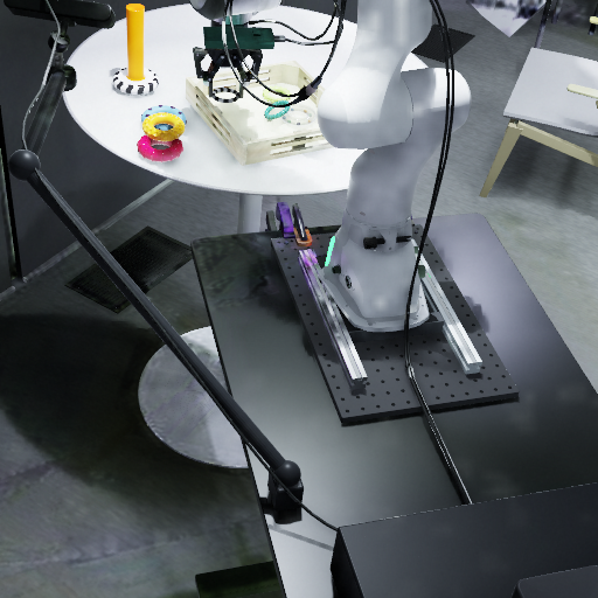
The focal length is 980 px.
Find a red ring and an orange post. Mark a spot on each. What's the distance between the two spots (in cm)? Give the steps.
Red ring: at (159, 155), depth ≈ 200.9 cm
Orange post: at (136, 32), depth ≈ 214.8 cm
Gap in the image plane ≈ 29.9 cm
Depth gap = 214.8 - 200.9 = 13.9 cm
Straight-line distance = √(gap in the image plane² + depth gap²) = √(29.9² + 13.9²) = 33.0 cm
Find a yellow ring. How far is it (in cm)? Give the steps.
Position in the image: (147, 130)
Opposite edges: (142, 126), (185, 126)
Size in pixels = 185 - 142 = 43 px
Physical size ≈ 9.0 cm
Depth = focal length · physical size / size in pixels = 980 · 9.0 / 43 = 205.1 cm
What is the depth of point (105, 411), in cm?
291.4
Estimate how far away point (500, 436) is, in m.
1.538
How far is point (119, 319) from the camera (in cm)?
322.2
